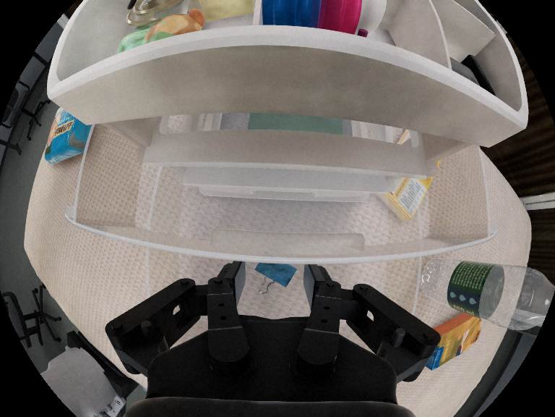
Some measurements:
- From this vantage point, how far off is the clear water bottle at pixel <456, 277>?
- about 0.153 meters
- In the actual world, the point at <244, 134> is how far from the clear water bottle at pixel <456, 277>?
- about 0.258 meters
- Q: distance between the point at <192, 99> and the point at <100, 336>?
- about 0.440 meters
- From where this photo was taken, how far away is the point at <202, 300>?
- about 0.095 meters
